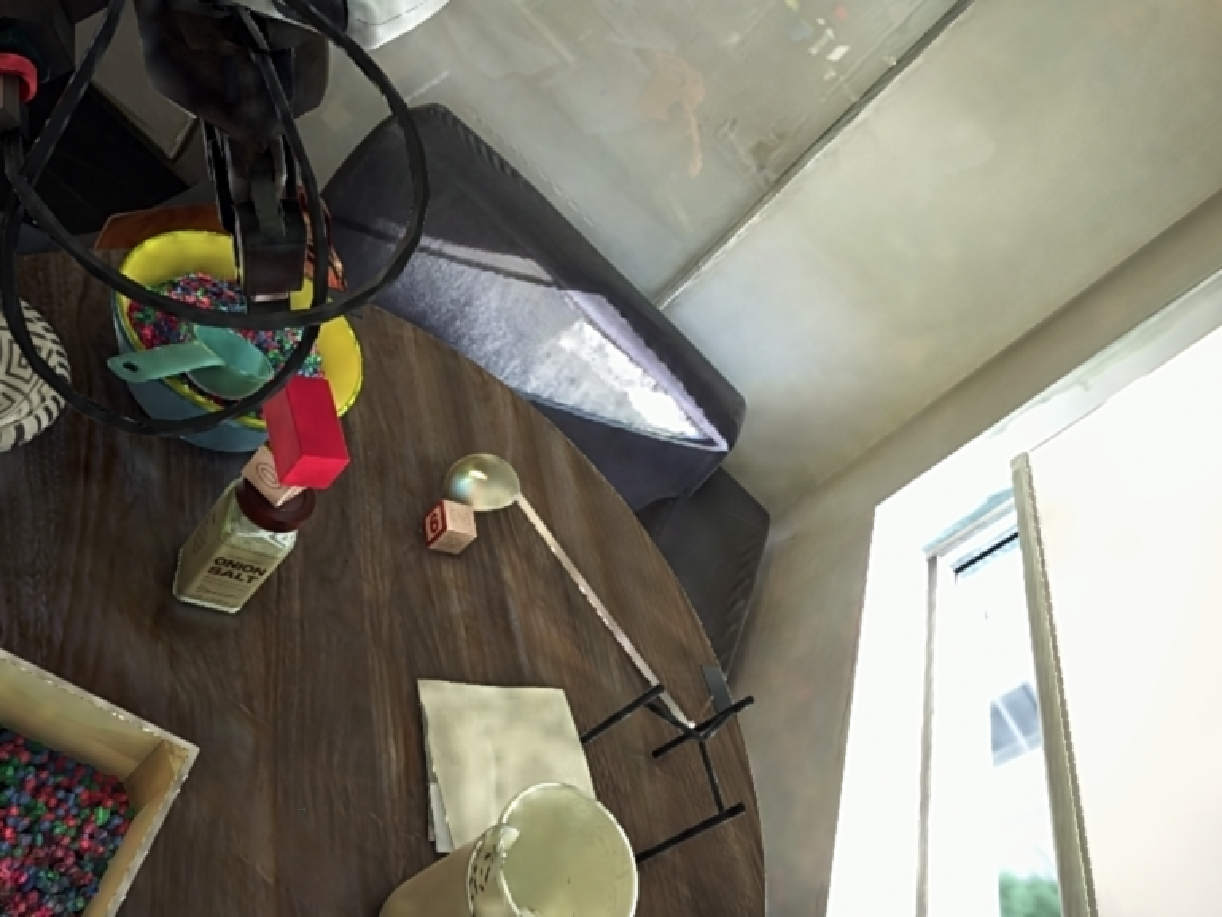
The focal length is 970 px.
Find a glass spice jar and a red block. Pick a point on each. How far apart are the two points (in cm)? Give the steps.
Glass spice jar: at (218, 553), depth ~ 57.8 cm
Red block: at (319, 430), depth ~ 53.9 cm
Offset in the image plane ~ 10.1 cm
Depth offset = 57.8 - 53.9 = 3.9 cm
Distance = sqrt(offset in the image plane**2 + depth offset**2) = sqrt(10.1**2 + 3.9**2) = 10.8 cm
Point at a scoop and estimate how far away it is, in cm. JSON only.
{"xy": [226, 355], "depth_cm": 70.7}
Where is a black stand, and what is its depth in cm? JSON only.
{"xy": [739, 707], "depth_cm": 75.0}
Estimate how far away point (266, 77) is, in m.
0.348
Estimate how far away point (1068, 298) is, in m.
1.937
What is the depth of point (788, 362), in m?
2.173
